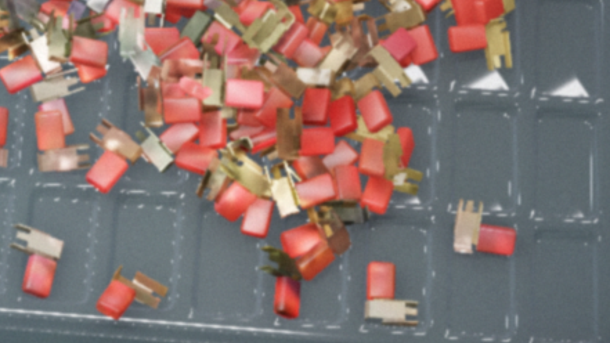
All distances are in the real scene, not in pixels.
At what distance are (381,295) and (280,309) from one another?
31 mm

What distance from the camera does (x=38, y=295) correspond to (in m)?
0.67

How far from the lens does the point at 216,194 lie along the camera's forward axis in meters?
0.68

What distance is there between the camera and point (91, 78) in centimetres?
69.5

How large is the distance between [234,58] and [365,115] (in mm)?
43

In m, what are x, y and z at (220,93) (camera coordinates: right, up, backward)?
(-0.025, 0.023, -0.687)

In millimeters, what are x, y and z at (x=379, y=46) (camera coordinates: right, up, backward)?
(23, 38, -702)

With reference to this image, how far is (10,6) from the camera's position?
2.275ft

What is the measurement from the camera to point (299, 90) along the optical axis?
0.69 m

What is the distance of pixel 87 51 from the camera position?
692mm

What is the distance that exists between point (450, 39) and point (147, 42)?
0.09 metres

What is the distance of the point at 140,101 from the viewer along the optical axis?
0.69 m

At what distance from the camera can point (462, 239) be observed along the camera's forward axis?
694mm

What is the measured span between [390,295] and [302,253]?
29mm

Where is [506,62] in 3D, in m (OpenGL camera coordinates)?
(0.063, 0.034, -0.717)

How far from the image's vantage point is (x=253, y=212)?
68.4 centimetres

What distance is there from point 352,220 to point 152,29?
8.5 centimetres
